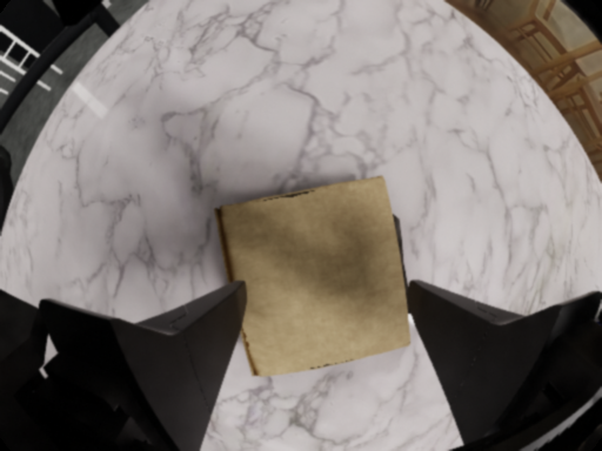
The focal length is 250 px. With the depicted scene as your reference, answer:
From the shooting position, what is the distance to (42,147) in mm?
178

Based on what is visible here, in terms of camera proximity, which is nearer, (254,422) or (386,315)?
(386,315)

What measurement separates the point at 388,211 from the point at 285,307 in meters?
0.083

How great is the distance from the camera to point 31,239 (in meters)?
0.173

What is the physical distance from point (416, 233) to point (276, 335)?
123mm

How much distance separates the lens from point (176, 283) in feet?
0.571

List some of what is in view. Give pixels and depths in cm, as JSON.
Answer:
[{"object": "flat brown cardboard package", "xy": [300, 263], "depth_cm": 14.3}]

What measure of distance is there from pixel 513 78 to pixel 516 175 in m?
0.132

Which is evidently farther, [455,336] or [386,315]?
[386,315]

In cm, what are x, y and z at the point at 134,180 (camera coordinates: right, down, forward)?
(-13.8, -3.8, 17.7)

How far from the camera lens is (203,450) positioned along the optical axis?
0.543 ft

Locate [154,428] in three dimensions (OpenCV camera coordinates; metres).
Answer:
(-0.036, 0.050, 0.041)

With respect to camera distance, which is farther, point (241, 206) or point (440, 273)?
point (440, 273)

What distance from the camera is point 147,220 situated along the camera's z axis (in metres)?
0.176

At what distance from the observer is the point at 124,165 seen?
0.584 feet

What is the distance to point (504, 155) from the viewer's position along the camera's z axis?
0.598 feet

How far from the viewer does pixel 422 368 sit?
172 millimetres

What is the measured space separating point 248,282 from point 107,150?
182 mm
